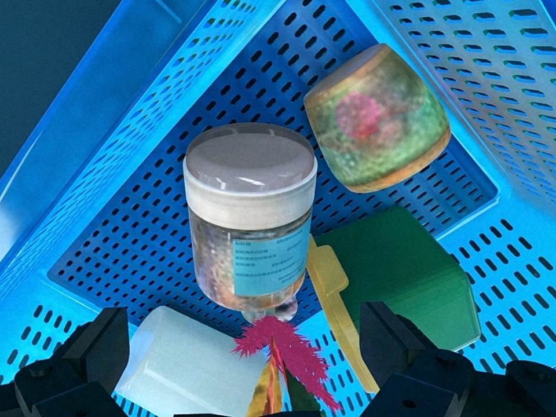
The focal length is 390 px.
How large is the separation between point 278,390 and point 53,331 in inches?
6.43

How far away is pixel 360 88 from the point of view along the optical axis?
6.57 inches

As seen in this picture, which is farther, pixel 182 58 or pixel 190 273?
pixel 190 273

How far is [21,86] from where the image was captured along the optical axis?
20.2 centimetres

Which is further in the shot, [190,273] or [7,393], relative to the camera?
[190,273]

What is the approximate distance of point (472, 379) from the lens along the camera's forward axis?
10.1 centimetres

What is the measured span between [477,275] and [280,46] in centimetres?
18.6

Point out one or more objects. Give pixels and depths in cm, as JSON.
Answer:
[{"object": "colorful feather toy", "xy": [279, 337], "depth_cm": 25.4}, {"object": "clear jar", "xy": [278, 273], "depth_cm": 19.7}, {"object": "blue basket", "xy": [72, 182], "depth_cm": 12.3}]

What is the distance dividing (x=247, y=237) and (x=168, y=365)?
12.6 centimetres

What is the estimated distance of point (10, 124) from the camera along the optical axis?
0.21 meters

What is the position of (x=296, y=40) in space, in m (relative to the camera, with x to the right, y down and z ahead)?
(0.009, -0.085, 0.198)

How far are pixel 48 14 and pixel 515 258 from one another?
293 millimetres

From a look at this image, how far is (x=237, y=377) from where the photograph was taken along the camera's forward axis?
26.9cm

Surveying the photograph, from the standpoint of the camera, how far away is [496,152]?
0.23 meters

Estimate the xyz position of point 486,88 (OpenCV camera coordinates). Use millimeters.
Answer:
(89, -52, 174)

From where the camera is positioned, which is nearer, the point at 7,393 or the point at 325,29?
the point at 7,393

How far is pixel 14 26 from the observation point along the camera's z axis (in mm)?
185

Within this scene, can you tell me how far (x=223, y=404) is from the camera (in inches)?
10.21
